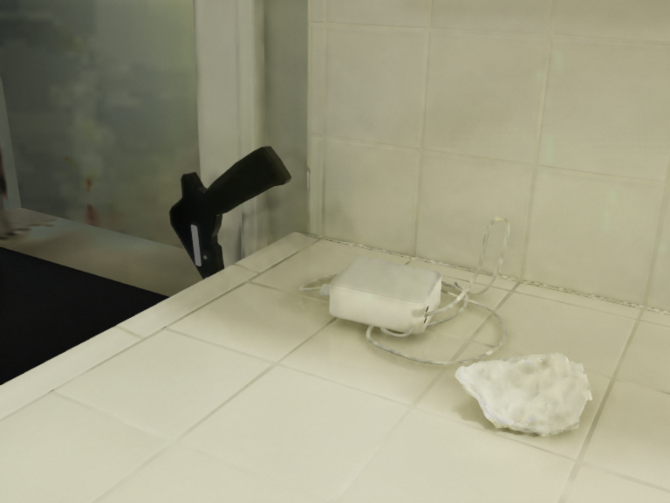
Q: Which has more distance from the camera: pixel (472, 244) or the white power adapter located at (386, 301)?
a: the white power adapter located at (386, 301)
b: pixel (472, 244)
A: b
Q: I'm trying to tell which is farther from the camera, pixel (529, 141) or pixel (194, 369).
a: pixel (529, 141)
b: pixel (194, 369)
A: a
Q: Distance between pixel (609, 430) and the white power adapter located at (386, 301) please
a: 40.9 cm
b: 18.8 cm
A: b
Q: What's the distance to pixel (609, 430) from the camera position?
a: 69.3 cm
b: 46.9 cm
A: b
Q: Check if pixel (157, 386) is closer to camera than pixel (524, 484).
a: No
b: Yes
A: a
